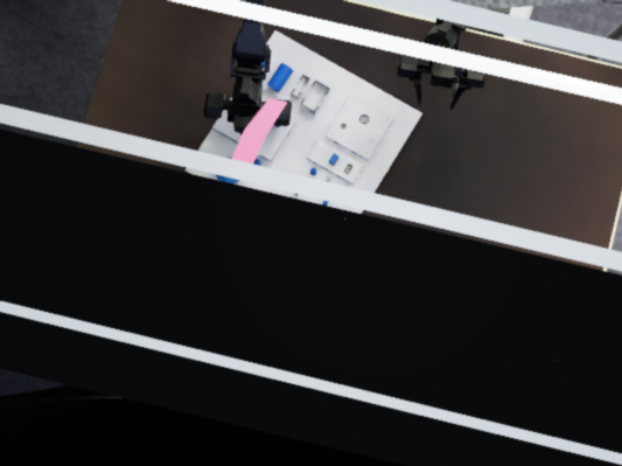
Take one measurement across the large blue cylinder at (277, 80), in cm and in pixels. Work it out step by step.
Physical span: about 6.4 cm
Edge pixels: (272, 89), (288, 65)
Apparent span = sqrt((288 - 272)^2 + (89 - 65)^2) = 29 px
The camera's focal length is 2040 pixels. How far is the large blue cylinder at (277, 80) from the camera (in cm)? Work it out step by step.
Distance from the camera = focal length * physical span / apparent span = 2040 * 6.4 / 29 = 450.2 cm
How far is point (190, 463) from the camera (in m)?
5.18
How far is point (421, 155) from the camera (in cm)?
452.7
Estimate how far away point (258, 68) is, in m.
4.34
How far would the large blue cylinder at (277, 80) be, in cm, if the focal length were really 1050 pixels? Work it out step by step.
Distance from the camera = focal length * physical span / apparent span = 1050 * 6.4 / 29 = 231.7 cm
